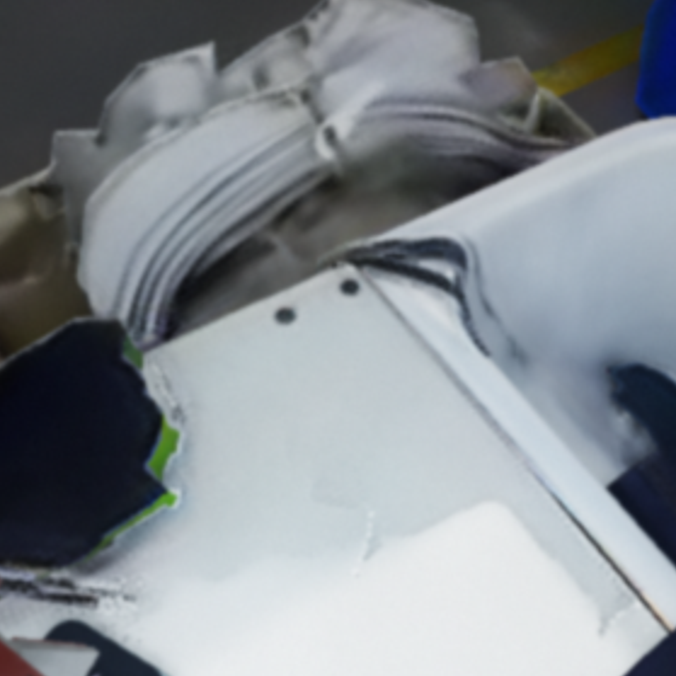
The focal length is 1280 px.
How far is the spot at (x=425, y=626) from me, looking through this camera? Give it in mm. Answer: Approximately 628 mm
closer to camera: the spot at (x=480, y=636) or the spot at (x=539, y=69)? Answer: The spot at (x=480, y=636)
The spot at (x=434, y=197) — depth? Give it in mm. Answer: Approximately 1077 mm
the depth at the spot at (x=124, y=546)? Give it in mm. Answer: Approximately 660 mm
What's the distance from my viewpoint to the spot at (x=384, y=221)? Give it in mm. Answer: Approximately 1031 mm
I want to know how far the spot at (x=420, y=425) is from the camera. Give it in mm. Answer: Approximately 700 mm
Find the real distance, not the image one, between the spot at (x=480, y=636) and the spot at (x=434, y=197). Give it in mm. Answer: Approximately 522 mm
